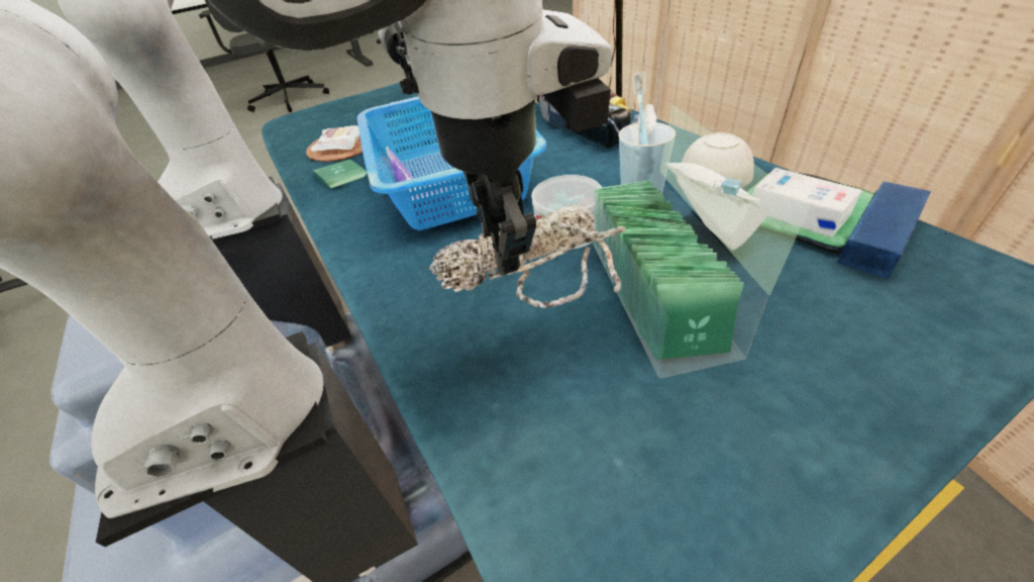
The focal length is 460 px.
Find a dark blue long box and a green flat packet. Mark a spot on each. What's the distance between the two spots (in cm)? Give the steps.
Dark blue long box: pixel (884, 244), depth ~ 53.6 cm
Green flat packet: pixel (327, 174), depth ~ 89.6 cm
Difference across the image ~ 82.4 cm
Depth difference = 89.6 - 53.6 = 36.0 cm
Total distance = sqrt(difference across the image**2 + depth difference**2) = sqrt(82.4**2 + 36.0**2) = 89.9 cm
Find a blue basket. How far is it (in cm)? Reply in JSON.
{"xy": [367, 121], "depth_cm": 83.3}
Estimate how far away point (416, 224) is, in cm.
71.5
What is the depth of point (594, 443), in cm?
43.4
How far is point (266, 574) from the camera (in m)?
0.707
